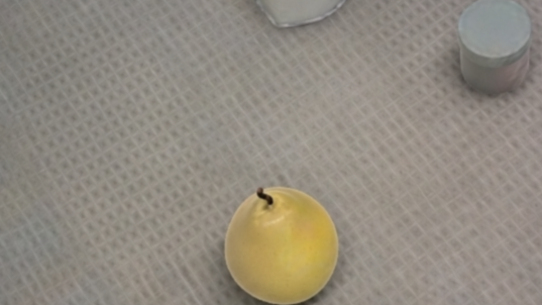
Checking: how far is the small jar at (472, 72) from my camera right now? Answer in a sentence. That's 997 millimetres.
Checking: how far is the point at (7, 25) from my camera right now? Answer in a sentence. That's 1104 millimetres.
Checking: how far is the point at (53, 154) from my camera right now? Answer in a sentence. That's 1040 millimetres.
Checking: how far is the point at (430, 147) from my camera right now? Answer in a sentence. That's 999 millimetres.
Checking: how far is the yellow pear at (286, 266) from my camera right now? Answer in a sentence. That's 901 millimetres.
